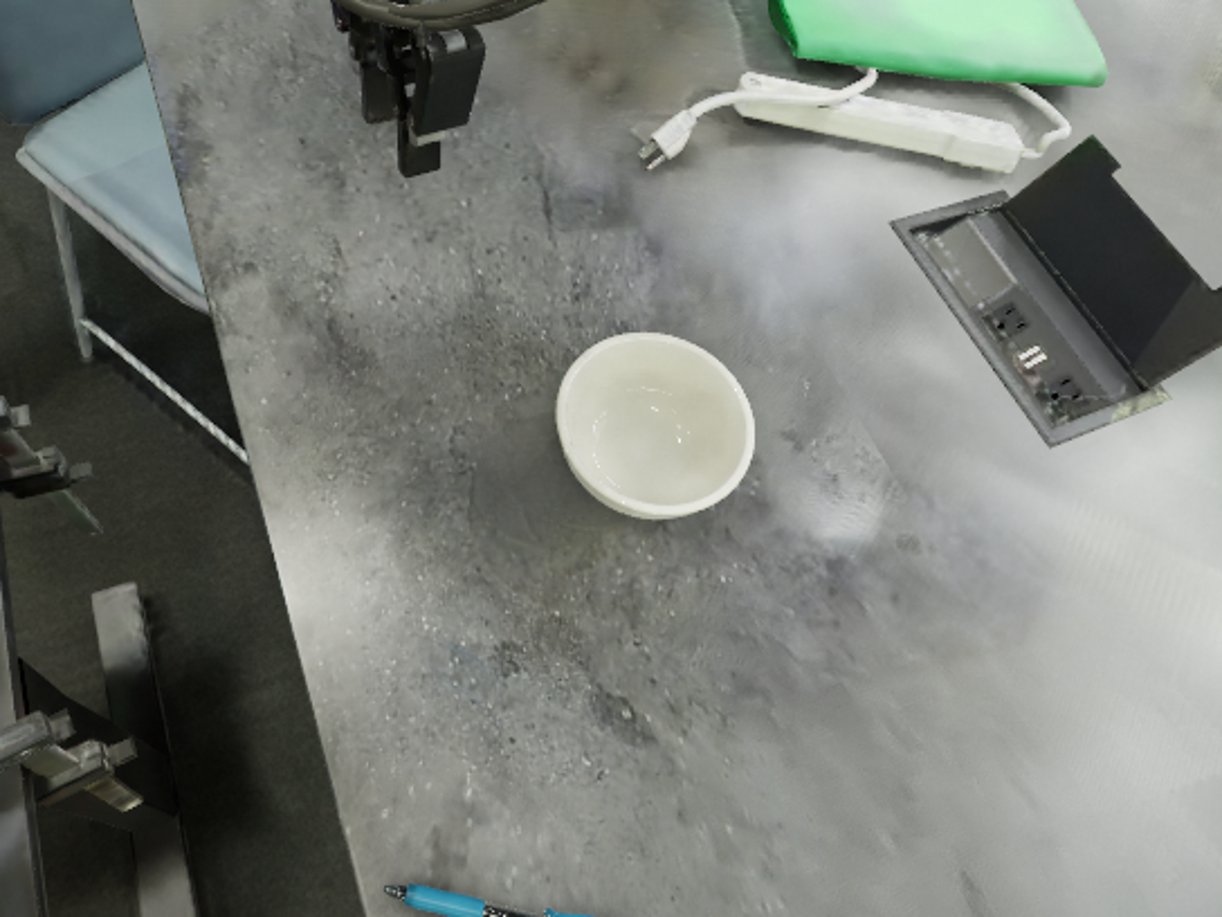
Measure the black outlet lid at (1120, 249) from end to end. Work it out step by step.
Actual span ≈ 19.7 cm
Opposite edges: (1053, 165), (1205, 354)
Apparent span = sqrt((1205 - 1053)^2 + (354 - 165)^2) = 243 px
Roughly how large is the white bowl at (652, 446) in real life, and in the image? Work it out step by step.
Actual span ≈ 13.1 cm
Opposite edges: (557, 425), (754, 425)
Apparent span = 754 - 557 = 197 px
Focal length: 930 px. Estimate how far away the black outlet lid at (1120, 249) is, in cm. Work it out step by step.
Depth = focal length * actual span / apparent span = 930 * 19.7 / 243 = 75.4 cm
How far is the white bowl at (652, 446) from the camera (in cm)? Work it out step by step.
Depth = focal length * actual span / apparent span = 930 * 13.1 / 197 = 61.8 cm
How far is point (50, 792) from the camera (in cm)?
54.9
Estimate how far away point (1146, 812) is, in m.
0.58
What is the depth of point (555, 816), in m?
0.53
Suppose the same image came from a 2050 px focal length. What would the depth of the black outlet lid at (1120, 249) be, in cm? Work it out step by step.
Depth = focal length * actual span / apparent span = 2050 * 19.7 / 243 = 166.2 cm
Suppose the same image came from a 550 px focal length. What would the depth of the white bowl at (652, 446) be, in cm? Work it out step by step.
Depth = focal length * actual span / apparent span = 550 * 13.1 / 197 = 36.6 cm
